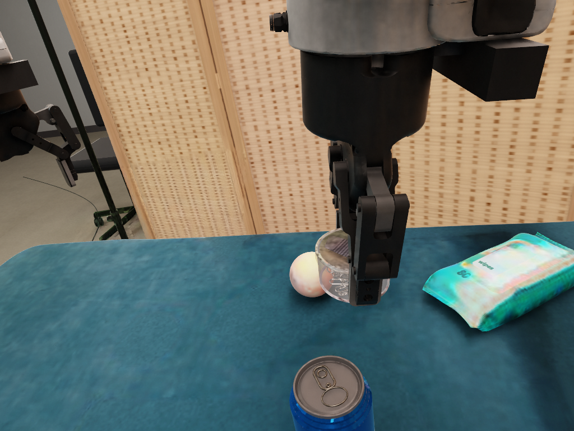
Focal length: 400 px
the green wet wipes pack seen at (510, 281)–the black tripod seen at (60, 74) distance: 1.152 m
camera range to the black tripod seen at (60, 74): 1.082 m
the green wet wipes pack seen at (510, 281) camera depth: 0.491 m
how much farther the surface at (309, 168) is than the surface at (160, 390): 0.860 m
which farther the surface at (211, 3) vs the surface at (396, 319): The surface at (211, 3)
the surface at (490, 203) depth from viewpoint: 1.161 m
